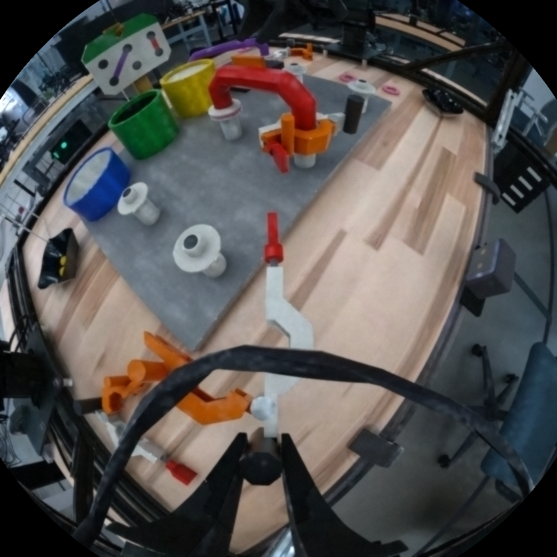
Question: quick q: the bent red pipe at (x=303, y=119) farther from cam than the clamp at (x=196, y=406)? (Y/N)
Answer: Y

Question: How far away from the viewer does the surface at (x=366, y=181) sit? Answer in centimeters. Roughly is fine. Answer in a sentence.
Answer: From the viewpoint of this photo, the surface at (x=366, y=181) is 23 centimeters away.

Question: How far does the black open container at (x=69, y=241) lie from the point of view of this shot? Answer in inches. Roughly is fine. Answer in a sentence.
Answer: The black open container at (x=69, y=241) has a depth from the camera of 9 inches.

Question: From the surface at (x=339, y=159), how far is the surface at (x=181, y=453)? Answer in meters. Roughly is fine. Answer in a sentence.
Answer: The segment joining the surface at (x=339, y=159) and the surface at (x=181, y=453) has a length of 0.36 meters.

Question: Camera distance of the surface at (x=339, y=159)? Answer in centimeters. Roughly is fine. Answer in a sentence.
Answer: From the lens, the surface at (x=339, y=159) is about 23 centimeters away.

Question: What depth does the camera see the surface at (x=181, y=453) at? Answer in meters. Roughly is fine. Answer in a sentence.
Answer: Along the camera's viewing axis, the surface at (x=181, y=453) is 0.17 meters out.

